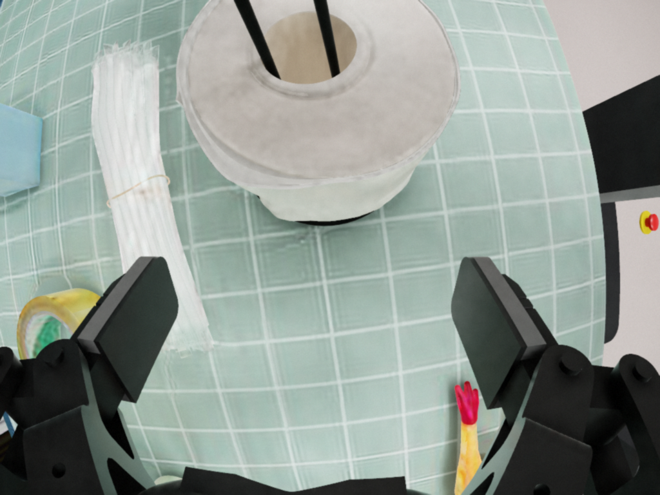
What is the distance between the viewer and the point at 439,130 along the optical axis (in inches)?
4.74

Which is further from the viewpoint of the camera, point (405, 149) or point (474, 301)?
point (405, 149)

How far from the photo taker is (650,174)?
0.951 feet

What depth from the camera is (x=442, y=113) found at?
0.12 meters

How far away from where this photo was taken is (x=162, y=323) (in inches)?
3.41

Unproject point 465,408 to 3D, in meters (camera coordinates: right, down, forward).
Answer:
(0.103, 0.124, 0.223)

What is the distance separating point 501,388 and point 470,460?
8.66 inches

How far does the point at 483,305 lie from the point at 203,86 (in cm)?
13.0

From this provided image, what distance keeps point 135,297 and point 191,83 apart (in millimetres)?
97

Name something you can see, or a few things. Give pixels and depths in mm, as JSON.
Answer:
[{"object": "rubber chicken", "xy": [466, 398], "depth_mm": 226}, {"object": "black toilet paper holder", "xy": [264, 51], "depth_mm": 115}]

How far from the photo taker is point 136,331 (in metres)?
0.07

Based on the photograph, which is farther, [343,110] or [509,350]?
[343,110]

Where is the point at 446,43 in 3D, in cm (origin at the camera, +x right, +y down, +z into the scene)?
(5.0, -8.8, 12.1)

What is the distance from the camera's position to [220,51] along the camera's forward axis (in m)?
0.12

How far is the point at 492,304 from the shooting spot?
7.1 cm

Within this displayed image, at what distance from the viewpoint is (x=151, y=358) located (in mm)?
78

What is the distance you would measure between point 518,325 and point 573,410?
2.3 cm

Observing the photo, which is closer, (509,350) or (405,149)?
(509,350)
